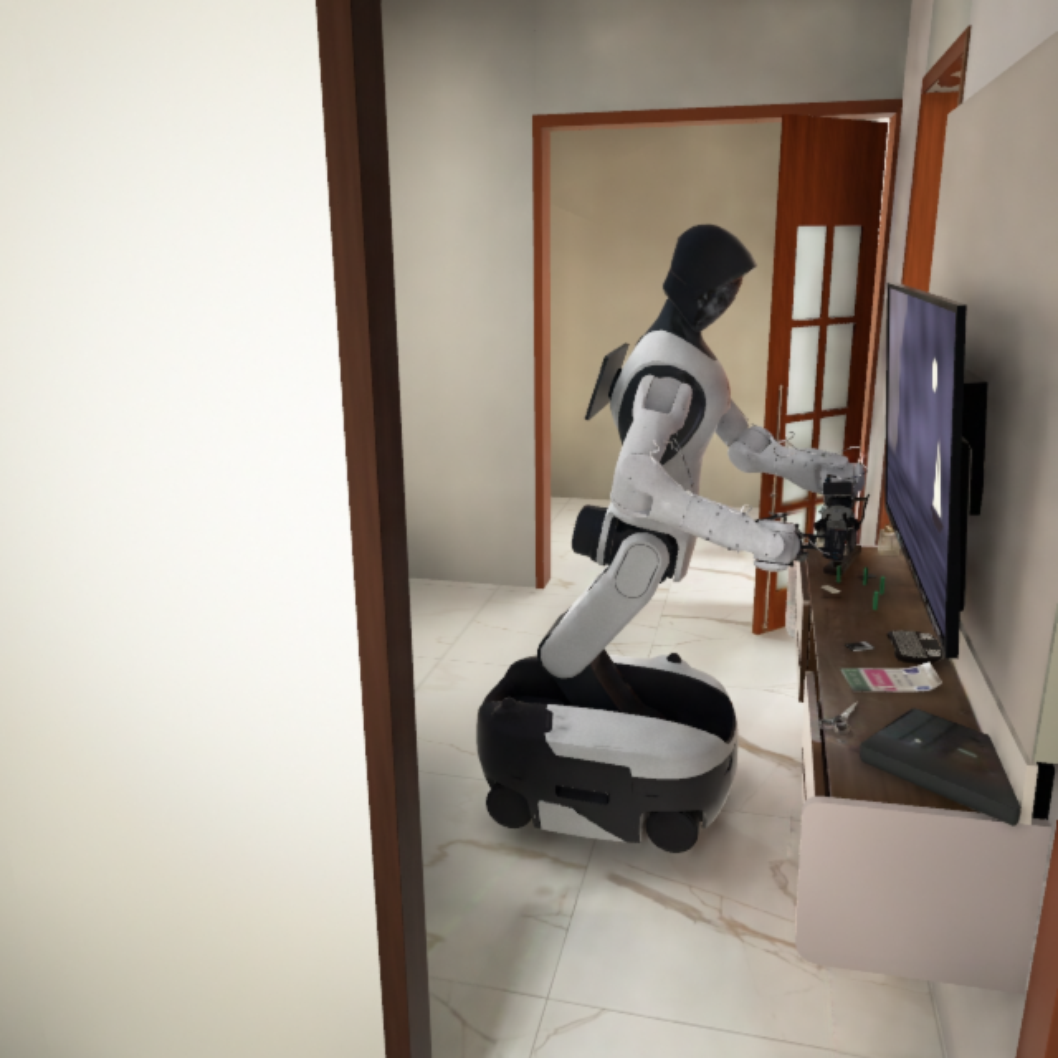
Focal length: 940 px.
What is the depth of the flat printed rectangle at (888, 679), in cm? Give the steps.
True span: about 17.1 cm
Edges: (848, 682), (938, 676)
Span in the image = sqrt((938 - 848)^2 + (682 - 676)^2) = 90 px
Distance = focal length * true span / span in the image = 940 * 17.1 / 90 = 178.6 cm
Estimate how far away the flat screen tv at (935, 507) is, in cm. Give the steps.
True span: about 59.0 cm
Edges: (934, 631), (937, 296)
Span in the image = sqrt((937 - 934)^2 + (631 - 296)^2) = 335 px
Distance = focal length * true span / span in the image = 940 * 59.0 / 335 = 165.6 cm
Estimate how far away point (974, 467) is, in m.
1.739
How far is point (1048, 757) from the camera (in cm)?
134.4
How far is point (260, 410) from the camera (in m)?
1.243
